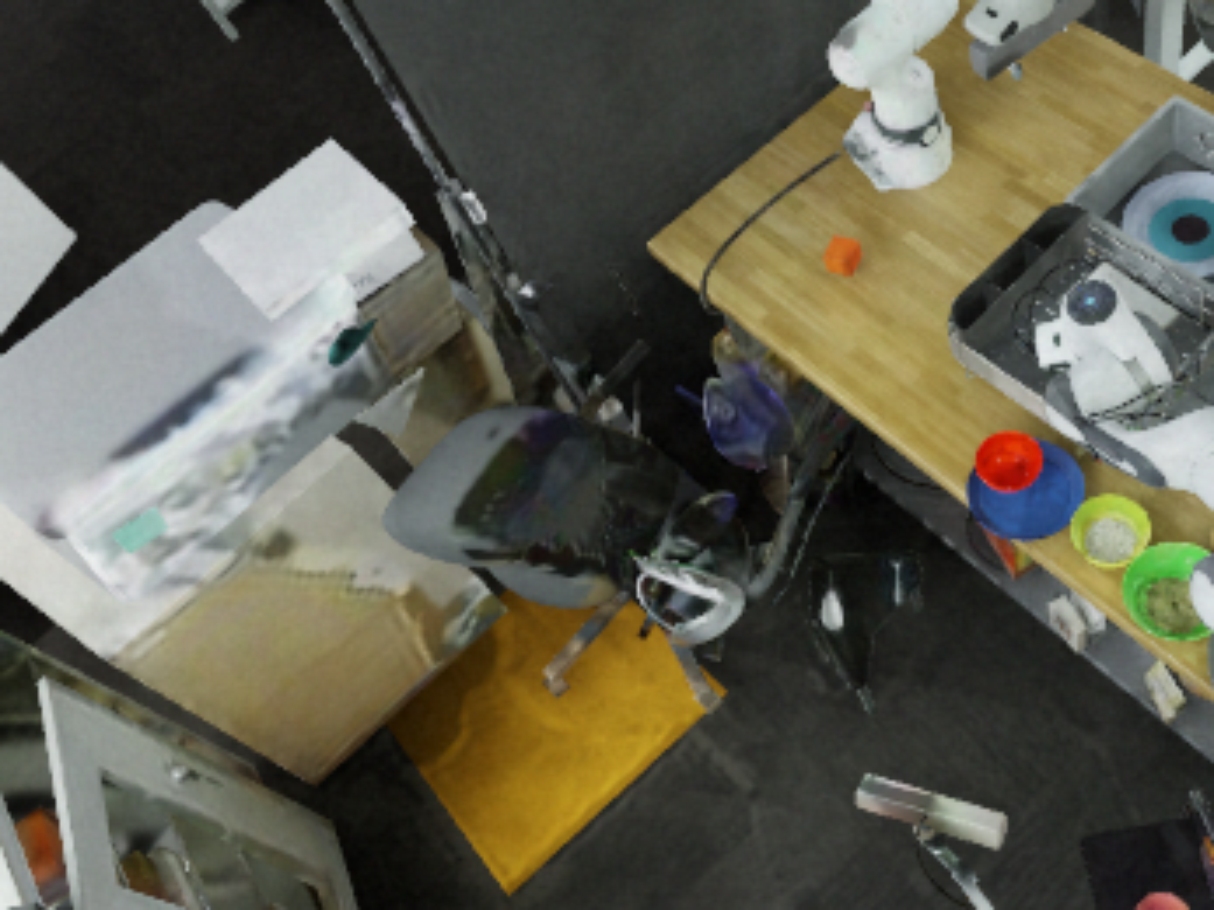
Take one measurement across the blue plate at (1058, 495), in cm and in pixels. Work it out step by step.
Real span ≈ 18.6 cm
Opposite edges: (976, 518), (1080, 469)
Span in pixels = √((1080 - 976)² + (518 - 469)²) = 115 px
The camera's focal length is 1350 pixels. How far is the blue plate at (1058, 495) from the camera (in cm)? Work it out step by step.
Distance = focal length × real span / span in pixels = 1350 × 18.6 / 115 = 218.3 cm
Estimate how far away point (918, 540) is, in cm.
304.5
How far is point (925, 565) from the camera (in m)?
3.012
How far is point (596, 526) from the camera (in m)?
2.439
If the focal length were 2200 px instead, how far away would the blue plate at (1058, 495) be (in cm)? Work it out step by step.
Distance = focal length × real span / span in pixels = 2200 × 18.6 / 115 = 355.8 cm
